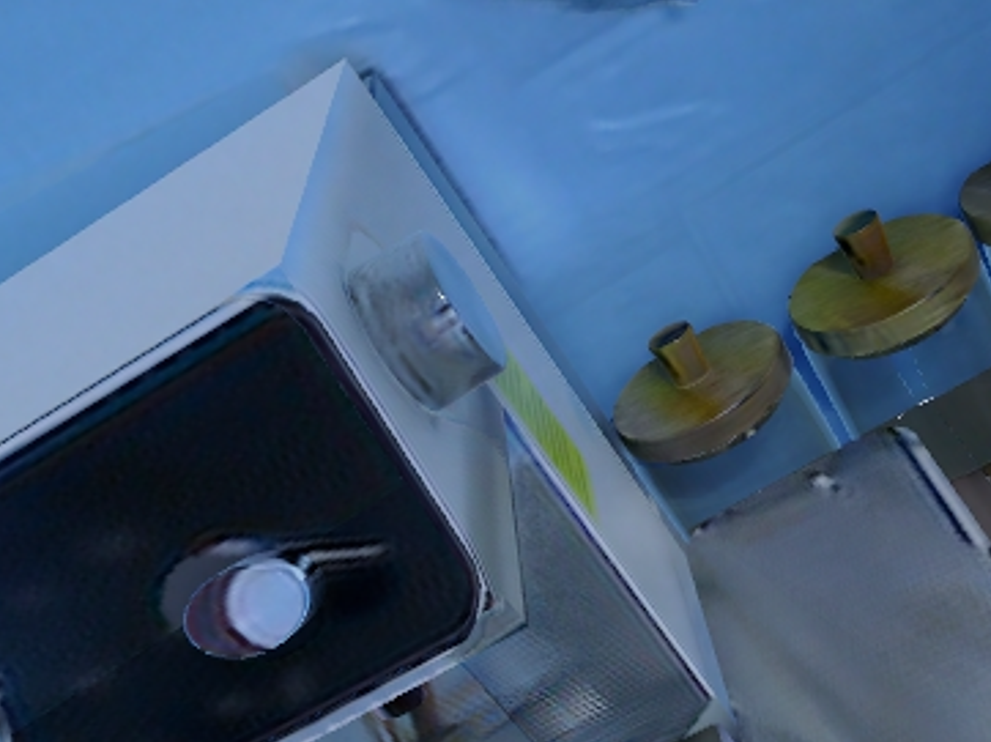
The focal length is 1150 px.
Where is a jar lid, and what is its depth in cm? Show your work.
Position in the image: (934, 258)
Edges: (791, 321), (971, 231)
Apparent size = sqrt((971 - 791)^2 + (321 - 231)^2) = 201 px
Real size: about 9.1 cm
Depth = focal length * real size / apparent size = 1150 * 9.1 / 201 = 52.1 cm
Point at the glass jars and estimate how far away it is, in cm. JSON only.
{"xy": [970, 357], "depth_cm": 53.2}
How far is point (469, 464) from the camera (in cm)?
30.5
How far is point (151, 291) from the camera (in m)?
0.299
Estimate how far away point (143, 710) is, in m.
0.273
